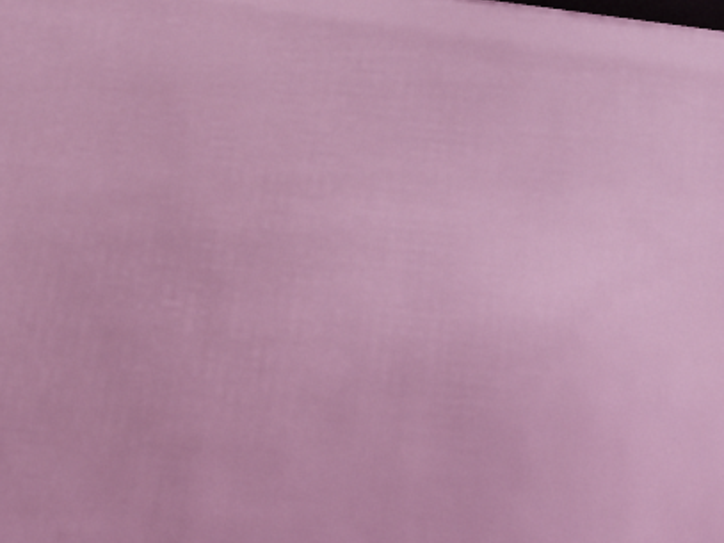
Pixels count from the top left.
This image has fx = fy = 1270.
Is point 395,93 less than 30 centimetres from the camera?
Yep
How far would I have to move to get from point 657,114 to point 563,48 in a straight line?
I'd say 1.7 centimetres.
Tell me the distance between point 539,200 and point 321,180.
I'd say 3.2 centimetres.
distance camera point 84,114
About 18.9 centimetres from the camera.
